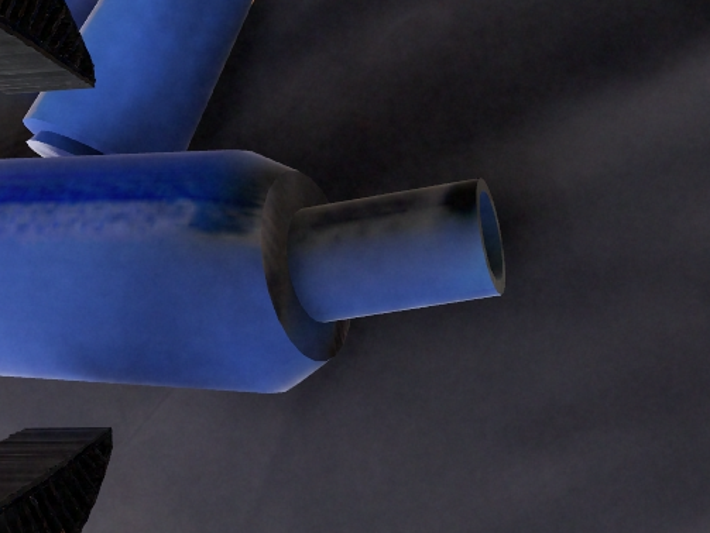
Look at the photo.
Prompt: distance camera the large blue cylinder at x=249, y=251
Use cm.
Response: 14.5

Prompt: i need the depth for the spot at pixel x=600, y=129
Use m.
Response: 0.167

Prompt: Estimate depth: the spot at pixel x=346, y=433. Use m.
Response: 0.181

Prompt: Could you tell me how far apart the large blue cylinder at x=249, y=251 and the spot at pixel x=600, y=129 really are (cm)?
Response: 9.7

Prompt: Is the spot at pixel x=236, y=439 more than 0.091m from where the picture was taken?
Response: yes

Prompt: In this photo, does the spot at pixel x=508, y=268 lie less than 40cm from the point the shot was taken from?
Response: yes

